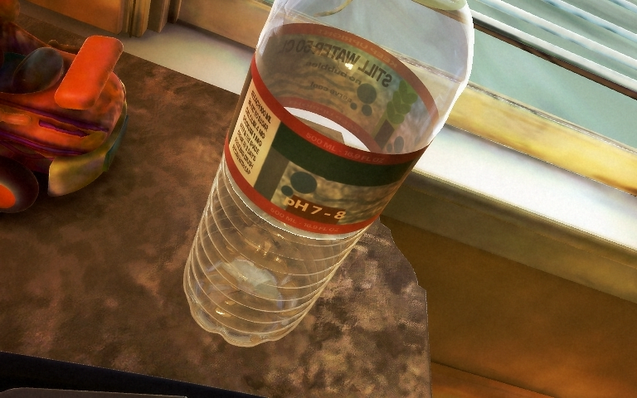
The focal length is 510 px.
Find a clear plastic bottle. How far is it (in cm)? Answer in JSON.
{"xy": [308, 104], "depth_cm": 13.9}
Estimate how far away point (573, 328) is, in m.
0.702
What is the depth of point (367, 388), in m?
0.249
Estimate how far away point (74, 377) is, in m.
0.156
